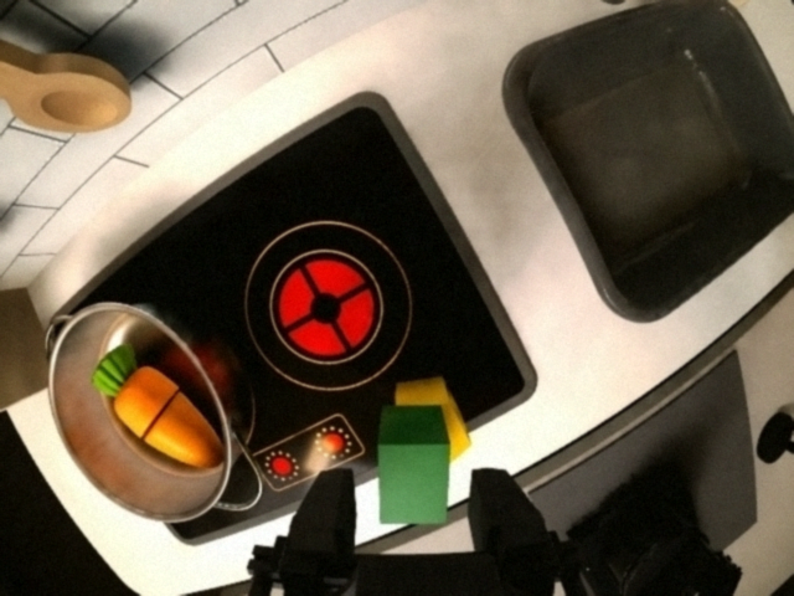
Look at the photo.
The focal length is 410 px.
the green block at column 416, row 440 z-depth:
0.144 meters
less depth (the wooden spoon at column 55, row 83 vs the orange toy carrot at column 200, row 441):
The wooden spoon
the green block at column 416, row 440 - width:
0.026 meters
